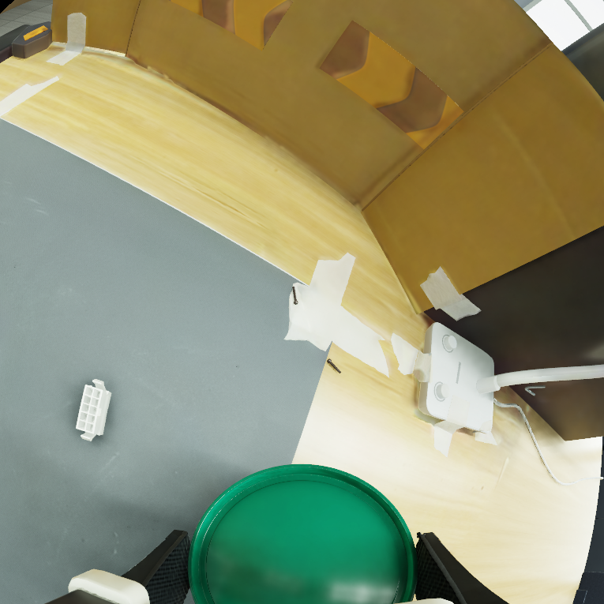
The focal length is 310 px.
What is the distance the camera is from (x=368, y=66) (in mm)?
181

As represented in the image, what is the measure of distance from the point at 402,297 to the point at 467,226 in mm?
91

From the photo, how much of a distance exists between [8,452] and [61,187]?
17.5 cm

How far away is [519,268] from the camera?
7.60 inches

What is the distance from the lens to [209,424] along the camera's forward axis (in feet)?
0.542

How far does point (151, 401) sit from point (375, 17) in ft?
0.930

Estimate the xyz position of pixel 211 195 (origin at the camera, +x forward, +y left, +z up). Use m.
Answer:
(0.223, 0.069, 0.082)

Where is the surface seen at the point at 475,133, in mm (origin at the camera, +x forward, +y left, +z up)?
(175, -119, 123)

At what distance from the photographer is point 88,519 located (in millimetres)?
112

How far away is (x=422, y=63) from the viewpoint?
162 mm

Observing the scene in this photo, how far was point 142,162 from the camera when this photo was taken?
206mm

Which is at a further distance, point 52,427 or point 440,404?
point 440,404

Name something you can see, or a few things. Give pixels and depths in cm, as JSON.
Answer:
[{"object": "white terminal", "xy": [91, 396], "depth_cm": 12.2}]

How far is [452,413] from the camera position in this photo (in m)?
0.232

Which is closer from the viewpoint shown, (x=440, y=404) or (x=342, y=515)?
(x=342, y=515)

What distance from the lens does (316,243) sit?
25.0 centimetres

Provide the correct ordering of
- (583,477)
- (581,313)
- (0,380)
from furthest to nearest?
1. (583,477)
2. (581,313)
3. (0,380)

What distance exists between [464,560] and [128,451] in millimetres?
317
